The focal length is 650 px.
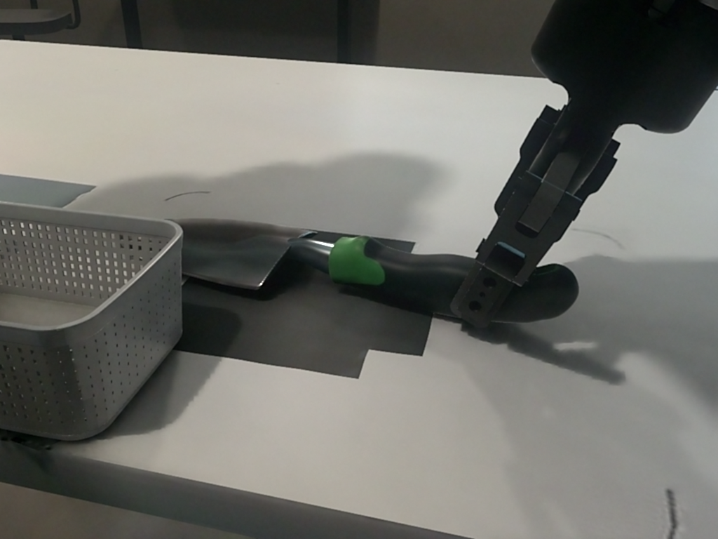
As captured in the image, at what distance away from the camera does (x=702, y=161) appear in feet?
1.99

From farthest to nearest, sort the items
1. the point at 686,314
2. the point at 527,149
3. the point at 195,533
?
the point at 195,533, the point at 686,314, the point at 527,149

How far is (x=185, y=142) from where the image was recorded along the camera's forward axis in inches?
24.46

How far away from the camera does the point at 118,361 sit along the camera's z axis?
271mm

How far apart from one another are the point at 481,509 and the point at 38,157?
50.3cm

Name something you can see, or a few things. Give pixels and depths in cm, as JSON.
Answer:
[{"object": "grey plastic basket", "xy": [46, 387], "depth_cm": 25.3}, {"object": "garden trowel", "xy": [374, 264], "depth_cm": 35.8}]

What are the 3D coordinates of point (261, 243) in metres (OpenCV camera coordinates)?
(-0.058, -0.016, 0.386)

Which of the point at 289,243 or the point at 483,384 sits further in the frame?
the point at 289,243

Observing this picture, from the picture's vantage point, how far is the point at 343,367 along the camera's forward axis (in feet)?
1.05

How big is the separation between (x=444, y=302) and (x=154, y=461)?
0.541 feet

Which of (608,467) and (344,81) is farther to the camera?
(344,81)

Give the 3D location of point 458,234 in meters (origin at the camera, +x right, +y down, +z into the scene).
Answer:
(0.069, -0.024, 0.454)

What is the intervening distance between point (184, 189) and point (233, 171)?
54mm

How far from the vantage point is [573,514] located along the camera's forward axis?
24.4 centimetres

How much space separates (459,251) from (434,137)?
0.25m

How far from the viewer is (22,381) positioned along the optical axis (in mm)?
254

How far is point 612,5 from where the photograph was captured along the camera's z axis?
0.786 feet

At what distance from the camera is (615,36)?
24.1 centimetres
